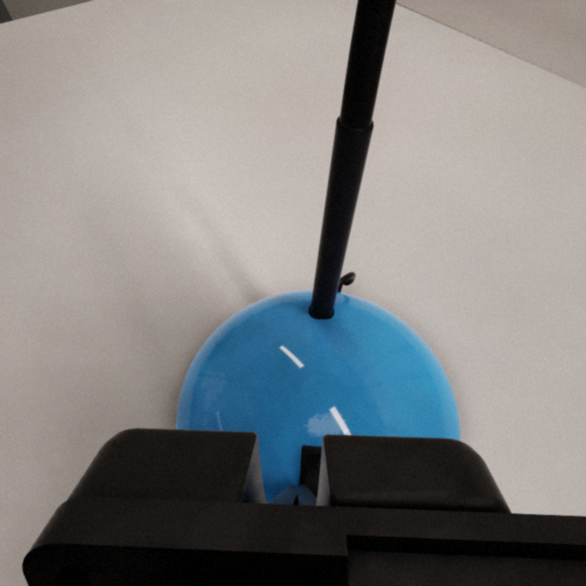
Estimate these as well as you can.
Pixel (33,359) farther than pixel (387,546) by? A rough figure will do.
20 cm

Pixel (346,113) farther than pixel (358,504) by? A rough figure will do.
8 cm

Pixel (301,107) farther than pixel (17,390) by? A rough figure will do.
16 cm

I want to know how far pixel (387,546) is from pixel (33,359). A rough figure will do.
26 cm

Find the depth of pixel (66,152). A rough figure will do.
36 cm

distance from pixel (66,152) to pixel (358,504)? A rough figure will do.
41 cm

